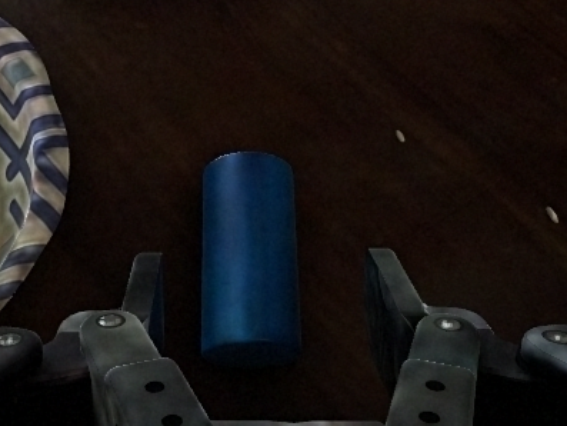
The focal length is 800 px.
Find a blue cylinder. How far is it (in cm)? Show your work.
Position in the image: (244, 300)
Endpoints: (251, 151), (251, 368)
Size in pixels = 368 - 151 = 217 px
True size ≈ 6.5 cm
Depth = focal length · true size / size in pixels = 800 · 6.5 / 217 = 24.0 cm
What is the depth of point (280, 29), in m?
0.31
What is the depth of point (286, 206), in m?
0.24
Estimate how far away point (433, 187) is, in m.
0.28
